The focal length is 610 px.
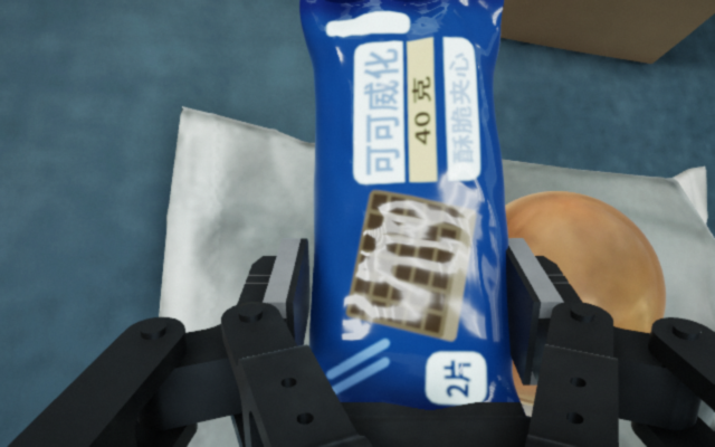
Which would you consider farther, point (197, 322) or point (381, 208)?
point (197, 322)

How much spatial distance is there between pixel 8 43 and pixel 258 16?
11.9 cm

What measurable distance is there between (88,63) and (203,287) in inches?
5.21

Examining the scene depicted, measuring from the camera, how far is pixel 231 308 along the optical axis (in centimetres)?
12.8

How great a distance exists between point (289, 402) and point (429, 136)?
0.087 meters

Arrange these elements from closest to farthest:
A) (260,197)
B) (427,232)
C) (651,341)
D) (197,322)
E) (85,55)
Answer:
(651,341), (427,232), (197,322), (260,197), (85,55)

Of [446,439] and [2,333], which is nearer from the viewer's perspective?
[446,439]

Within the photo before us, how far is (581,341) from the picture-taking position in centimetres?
11.7

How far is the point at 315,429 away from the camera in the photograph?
3.45 inches

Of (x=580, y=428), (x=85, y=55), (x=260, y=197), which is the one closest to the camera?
(x=580, y=428)

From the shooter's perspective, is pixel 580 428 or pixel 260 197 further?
pixel 260 197

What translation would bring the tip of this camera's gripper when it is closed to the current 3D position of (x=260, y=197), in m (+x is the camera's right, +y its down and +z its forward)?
(-0.053, -0.025, 0.092)

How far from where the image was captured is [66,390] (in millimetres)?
104

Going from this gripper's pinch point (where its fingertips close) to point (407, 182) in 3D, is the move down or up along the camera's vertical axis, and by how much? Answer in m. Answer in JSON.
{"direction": "up", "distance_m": 0.025}

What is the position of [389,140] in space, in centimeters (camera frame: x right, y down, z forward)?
(0.8, -2.2, 16.1)

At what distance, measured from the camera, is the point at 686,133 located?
357 millimetres

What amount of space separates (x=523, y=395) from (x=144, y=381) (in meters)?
0.150

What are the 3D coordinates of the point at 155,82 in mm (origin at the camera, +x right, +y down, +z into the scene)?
(-98, -68, 296)

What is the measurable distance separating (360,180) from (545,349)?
0.070 m

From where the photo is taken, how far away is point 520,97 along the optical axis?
34.0 cm

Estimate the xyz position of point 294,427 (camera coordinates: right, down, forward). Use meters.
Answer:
(-0.009, 0.029, 0.088)

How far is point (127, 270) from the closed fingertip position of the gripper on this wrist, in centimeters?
14.8

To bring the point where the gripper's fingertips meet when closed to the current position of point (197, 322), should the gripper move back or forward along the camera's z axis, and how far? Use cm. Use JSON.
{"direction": "forward", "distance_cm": 6.9}

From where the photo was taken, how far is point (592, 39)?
0.346 metres

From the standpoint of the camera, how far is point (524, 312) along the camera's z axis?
0.458ft

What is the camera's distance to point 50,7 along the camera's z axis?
0.297 meters

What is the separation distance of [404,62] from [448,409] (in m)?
0.098
